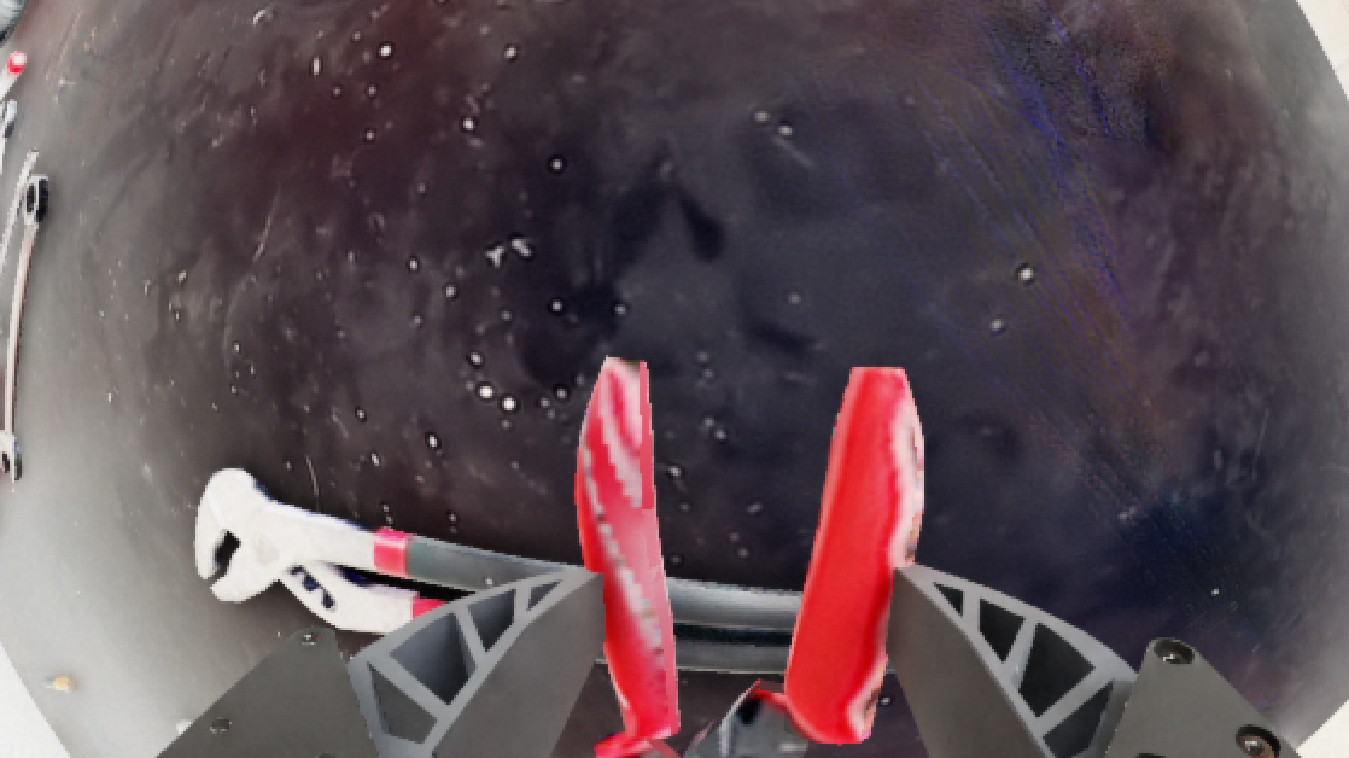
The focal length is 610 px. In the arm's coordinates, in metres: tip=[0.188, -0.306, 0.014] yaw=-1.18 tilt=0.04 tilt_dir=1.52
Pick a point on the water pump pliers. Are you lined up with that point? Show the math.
Water pump pliers: pixel (302, 541)
Going straight down, the gripper lands at: (750, 527)
Error right in the image ≈ -0.140 m
Error up in the image ≈ -0.011 m
Image right, in the arm's axes = (cos(yaw), sin(yaw)) = (cos(-1.18), sin(-1.18)) = (0.381, -0.925)
Image up, in the arm's axes = (-sin(yaw), cos(yaw)) = (0.925, 0.381)
Move = error right × image right + error up × image up = -0.140 × (0.381, -0.925) + (-0.011) × (0.925, 0.381) = (-0.064, 0.125) m
Target = tip + move = (0.188, -0.306) + (-0.064, 0.125) = (0.124, -0.181) m
Distance to move = √((-0.064)² + 0.125²) = 0.140 m
Lined up (within 0.02 m)? 0.140 ≥ 0.02, so no
